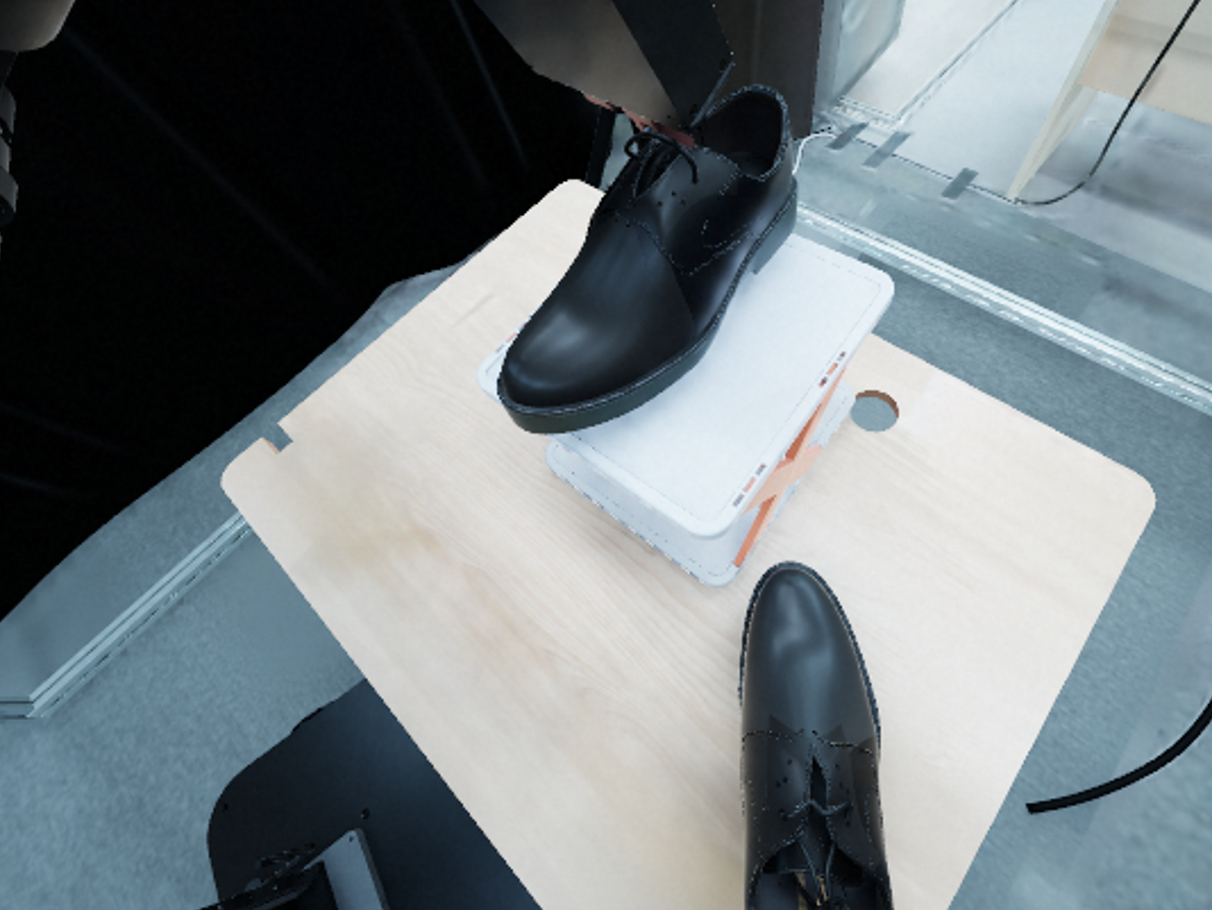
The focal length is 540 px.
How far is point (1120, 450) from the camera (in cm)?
123.7
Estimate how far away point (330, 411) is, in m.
0.645
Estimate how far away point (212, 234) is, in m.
1.279
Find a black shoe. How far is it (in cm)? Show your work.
Pixel: (647, 316)
Edges: (567, 433), (767, 86)
Span in pixels = √((767 - 567)² + (433 - 86)²) = 401 px
True span ≈ 27.2 cm
Distance = focal length × true span / span in pixels = 540 × 27.2 / 401 = 36.6 cm
